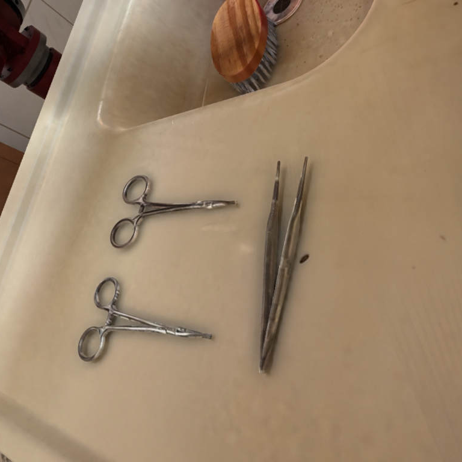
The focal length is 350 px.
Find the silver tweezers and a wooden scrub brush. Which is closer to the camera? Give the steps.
Silver tweezers: pixel (291, 236), depth ≈ 18.7 cm
Wooden scrub brush: pixel (239, 57), depth ≈ 37.9 cm
Comparison: 18.7 < 37.9
Closer to the camera: silver tweezers
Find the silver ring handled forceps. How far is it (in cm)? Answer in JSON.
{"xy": [179, 332], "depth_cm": 21.4}
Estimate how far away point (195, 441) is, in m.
0.189
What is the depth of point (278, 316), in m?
0.182
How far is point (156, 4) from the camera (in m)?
0.450
